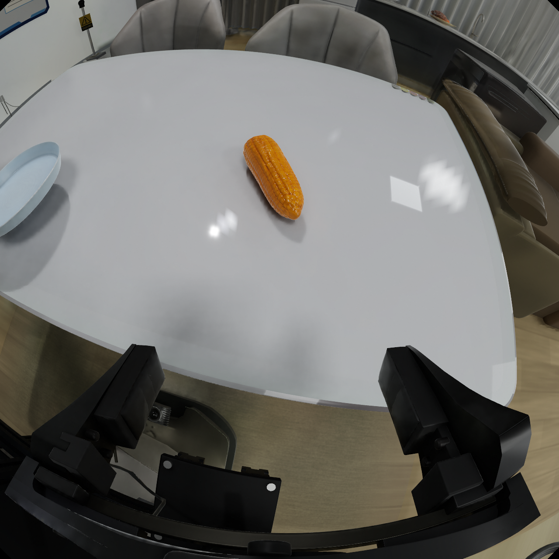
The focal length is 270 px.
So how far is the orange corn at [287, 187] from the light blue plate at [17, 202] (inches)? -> 14.5in
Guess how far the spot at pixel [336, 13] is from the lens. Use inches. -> 21.0in
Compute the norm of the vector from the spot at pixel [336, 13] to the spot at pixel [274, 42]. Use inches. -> 9.4in
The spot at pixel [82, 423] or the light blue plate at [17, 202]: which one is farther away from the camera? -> the light blue plate at [17, 202]
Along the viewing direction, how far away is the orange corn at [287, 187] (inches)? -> 10.8in
